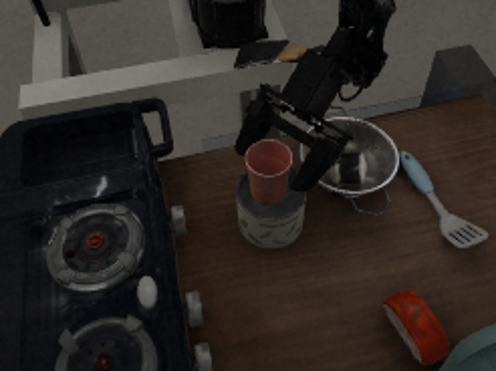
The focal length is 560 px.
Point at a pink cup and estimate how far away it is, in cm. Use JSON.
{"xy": [275, 164], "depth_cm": 51.7}
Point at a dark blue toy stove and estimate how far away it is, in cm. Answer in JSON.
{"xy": [91, 261], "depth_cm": 48.0}
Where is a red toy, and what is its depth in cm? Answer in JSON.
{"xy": [414, 311], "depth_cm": 45.6}
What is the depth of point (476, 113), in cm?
63.4
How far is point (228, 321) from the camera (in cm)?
48.9
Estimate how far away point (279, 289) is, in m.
0.507
